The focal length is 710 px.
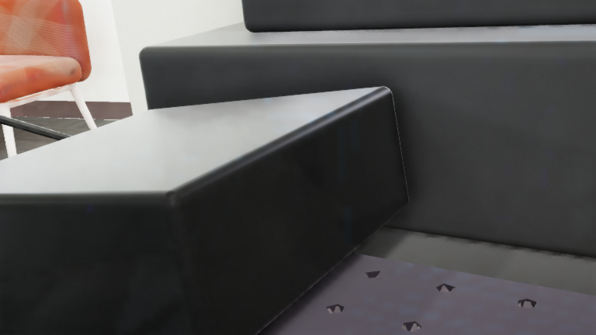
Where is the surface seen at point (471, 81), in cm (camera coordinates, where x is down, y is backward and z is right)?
(-3.1, -25.5, 6.3)

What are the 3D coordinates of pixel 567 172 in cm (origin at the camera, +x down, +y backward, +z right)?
(0.2, -24.7, 9.4)

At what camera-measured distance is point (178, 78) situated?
0.334 meters

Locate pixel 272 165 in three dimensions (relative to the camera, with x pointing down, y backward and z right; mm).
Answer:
(-1, -203, -7)

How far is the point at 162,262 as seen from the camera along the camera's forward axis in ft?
0.578

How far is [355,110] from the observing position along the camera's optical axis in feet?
0.805

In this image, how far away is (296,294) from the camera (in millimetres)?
212

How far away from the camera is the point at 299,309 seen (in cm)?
21.8

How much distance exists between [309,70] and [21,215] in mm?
134

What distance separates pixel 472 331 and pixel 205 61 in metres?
0.180

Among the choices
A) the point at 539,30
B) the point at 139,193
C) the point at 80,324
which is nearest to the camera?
the point at 139,193

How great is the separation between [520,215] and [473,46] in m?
0.065

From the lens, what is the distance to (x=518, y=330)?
19.5 cm

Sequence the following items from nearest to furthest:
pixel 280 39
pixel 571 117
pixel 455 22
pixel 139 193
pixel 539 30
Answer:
pixel 139 193 < pixel 571 117 < pixel 539 30 < pixel 455 22 < pixel 280 39

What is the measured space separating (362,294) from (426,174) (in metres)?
0.072

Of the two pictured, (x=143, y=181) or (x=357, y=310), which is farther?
(x=357, y=310)

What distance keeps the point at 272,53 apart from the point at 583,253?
146 mm

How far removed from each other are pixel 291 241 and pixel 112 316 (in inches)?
2.16

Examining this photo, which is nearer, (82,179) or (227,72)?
(82,179)

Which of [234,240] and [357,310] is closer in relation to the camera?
[234,240]

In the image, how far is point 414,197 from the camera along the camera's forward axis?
284mm

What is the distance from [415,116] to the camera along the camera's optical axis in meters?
0.272

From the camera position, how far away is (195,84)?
329 mm
